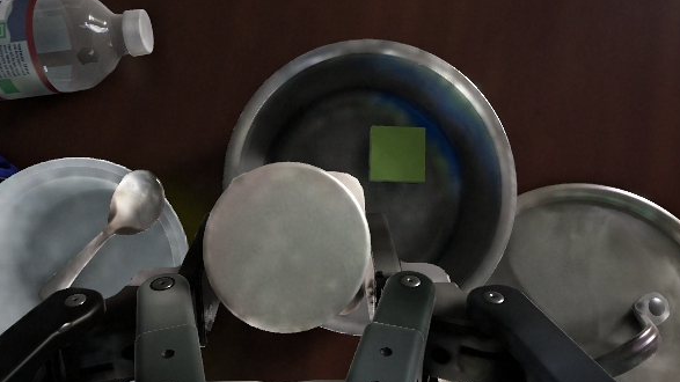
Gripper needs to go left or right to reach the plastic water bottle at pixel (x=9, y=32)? Left
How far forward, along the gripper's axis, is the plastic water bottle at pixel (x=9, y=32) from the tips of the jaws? 0.172 m
